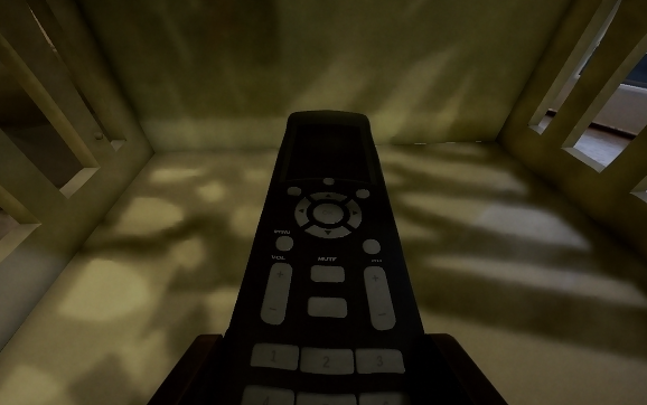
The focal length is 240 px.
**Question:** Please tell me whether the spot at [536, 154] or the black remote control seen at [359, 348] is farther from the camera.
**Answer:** spot at [536, 154]

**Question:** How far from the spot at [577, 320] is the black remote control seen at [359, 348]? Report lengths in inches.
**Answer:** 6

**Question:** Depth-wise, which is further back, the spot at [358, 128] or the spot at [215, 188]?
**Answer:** spot at [215, 188]

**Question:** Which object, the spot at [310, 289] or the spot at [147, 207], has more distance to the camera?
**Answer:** spot at [147, 207]

